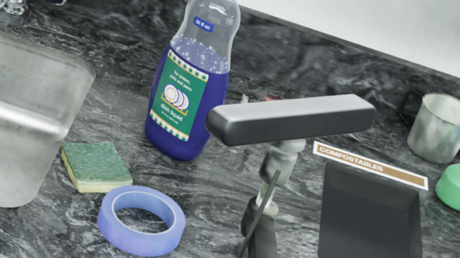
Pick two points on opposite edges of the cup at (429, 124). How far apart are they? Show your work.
True span: about 10.9 cm
Edges: (429, 93), (429, 161)
Span in pixels = 161 - 93 = 68 px
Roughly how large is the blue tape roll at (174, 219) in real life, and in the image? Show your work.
True span: about 10.3 cm
Edges: (100, 207), (181, 234)
Span in pixels = sqrt((181 - 100)^2 + (234 - 207)^2) = 85 px
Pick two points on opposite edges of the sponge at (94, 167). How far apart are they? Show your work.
True span: about 7.8 cm
Edges: (65, 167), (126, 167)
Span in pixels = 126 - 65 = 61 px
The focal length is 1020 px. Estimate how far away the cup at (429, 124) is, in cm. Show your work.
Depth = focal length * true span / span in pixels = 1020 * 10.9 / 68 = 163.5 cm
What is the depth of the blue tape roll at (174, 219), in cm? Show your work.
Depth = focal length * true span / span in pixels = 1020 * 10.3 / 85 = 123.6 cm
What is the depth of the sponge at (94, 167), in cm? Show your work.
Depth = focal length * true span / span in pixels = 1020 * 7.8 / 61 = 130.4 cm
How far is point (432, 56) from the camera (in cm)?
160.5
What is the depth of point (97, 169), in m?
1.307
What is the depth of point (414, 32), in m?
1.588
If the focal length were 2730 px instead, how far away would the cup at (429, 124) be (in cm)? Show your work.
Depth = focal length * true span / span in pixels = 2730 * 10.9 / 68 = 437.6 cm
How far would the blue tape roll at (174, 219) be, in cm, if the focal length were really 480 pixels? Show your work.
Depth = focal length * true span / span in pixels = 480 * 10.3 / 85 = 58.2 cm
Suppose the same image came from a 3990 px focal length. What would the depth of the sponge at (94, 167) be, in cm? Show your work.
Depth = focal length * true span / span in pixels = 3990 * 7.8 / 61 = 510.2 cm
